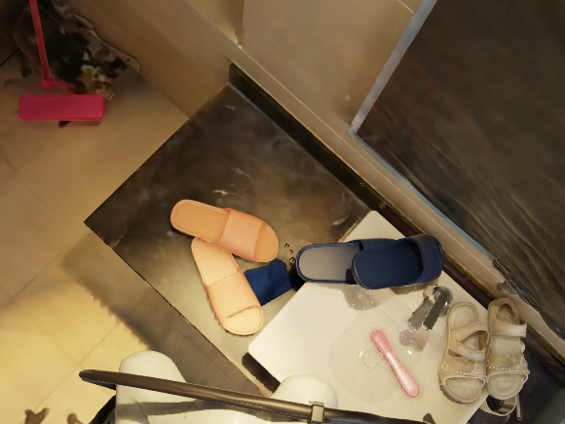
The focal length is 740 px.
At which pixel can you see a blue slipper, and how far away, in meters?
[406,270], 1.608 meters

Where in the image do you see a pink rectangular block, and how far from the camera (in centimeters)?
(84, 111), 235.1 centimeters

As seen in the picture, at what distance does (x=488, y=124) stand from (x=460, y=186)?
25.1cm

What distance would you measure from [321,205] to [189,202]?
32.6 cm

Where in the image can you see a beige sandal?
(508, 324)

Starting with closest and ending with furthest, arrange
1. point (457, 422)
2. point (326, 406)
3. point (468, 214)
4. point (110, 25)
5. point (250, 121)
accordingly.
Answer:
point (326, 406), point (468, 214), point (457, 422), point (250, 121), point (110, 25)

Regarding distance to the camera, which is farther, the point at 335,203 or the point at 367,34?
the point at 335,203

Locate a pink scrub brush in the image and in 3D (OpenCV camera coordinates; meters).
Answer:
(413, 389), at (0.297, 0.402, 1.671)

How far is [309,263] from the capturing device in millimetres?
1641

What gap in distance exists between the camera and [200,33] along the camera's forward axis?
1802mm

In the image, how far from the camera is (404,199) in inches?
65.74

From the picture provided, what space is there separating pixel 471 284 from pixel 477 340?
15.1 centimetres

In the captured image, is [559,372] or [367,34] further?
[559,372]

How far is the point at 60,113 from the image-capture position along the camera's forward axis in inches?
92.23

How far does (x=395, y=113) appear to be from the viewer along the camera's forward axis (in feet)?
4.203

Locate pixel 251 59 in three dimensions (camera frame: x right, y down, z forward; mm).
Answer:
(-70, -349, 1688)

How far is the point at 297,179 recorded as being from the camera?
6.003 feet

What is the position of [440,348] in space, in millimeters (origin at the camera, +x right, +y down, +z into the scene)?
(361, 311, 1683)

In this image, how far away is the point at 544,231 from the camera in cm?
122.3

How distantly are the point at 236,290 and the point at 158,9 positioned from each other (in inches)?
29.86

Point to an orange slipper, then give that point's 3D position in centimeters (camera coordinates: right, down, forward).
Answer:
(222, 229), at (-14.4, 4.2, 176.0)

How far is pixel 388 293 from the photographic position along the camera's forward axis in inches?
66.09
